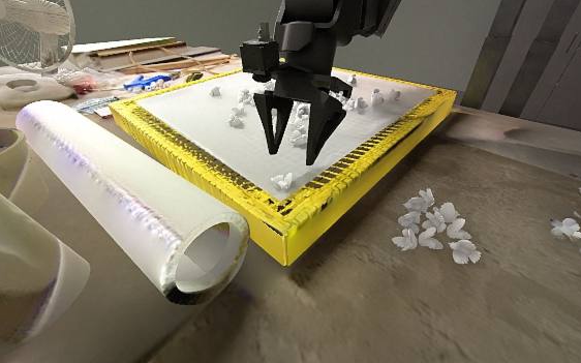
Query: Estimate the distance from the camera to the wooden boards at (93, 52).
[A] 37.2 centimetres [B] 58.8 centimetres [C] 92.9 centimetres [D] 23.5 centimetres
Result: [C] 92.9 centimetres
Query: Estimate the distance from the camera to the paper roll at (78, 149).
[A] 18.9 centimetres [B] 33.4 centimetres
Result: [B] 33.4 centimetres
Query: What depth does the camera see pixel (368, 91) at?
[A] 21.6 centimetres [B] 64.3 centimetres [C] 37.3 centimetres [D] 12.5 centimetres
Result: [B] 64.3 centimetres
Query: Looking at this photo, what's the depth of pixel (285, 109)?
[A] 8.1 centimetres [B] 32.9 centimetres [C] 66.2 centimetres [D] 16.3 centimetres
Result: [B] 32.9 centimetres
